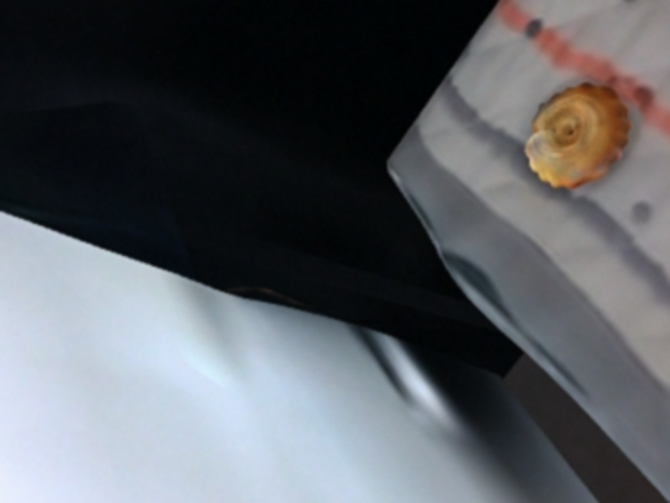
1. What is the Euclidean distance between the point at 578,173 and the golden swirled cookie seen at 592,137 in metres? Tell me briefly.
Estimated: 0.015 m.
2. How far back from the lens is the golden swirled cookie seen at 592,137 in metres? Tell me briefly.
Around 0.367 m.
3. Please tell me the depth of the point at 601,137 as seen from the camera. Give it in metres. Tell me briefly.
Roughly 0.366 m.
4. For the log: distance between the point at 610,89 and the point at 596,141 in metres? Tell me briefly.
Around 0.023 m, point to point.
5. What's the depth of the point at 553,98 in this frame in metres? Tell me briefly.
0.387 m or so.
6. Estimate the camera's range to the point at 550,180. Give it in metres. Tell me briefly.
I'd say 0.382 m.
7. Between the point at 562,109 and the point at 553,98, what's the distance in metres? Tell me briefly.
Approximately 0.010 m.
